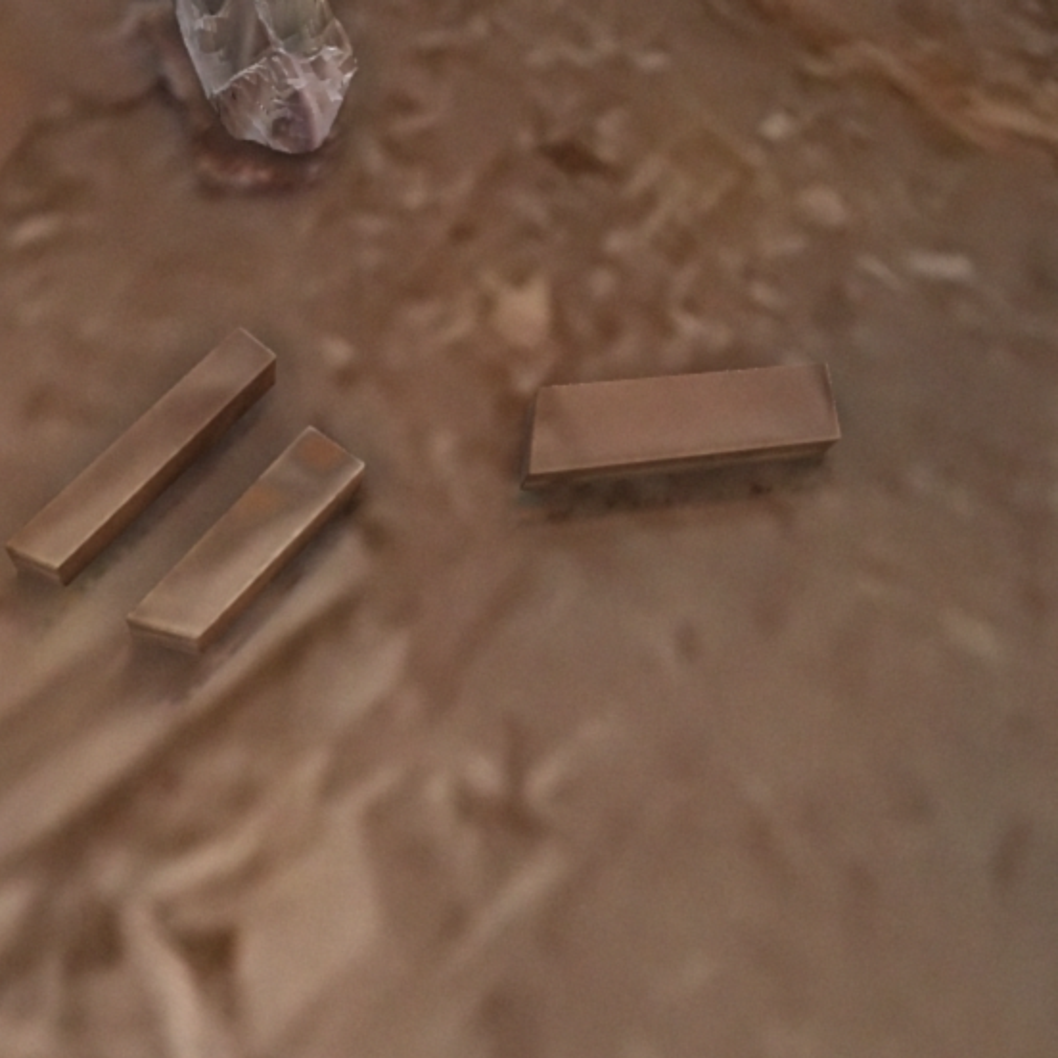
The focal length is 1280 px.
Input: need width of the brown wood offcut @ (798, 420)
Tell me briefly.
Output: Somewhere near 1.6 cm.
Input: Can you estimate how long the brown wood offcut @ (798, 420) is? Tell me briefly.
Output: Probably 5.2 cm.
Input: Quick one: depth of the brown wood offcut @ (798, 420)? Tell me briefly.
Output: 20.7 cm, roughly.
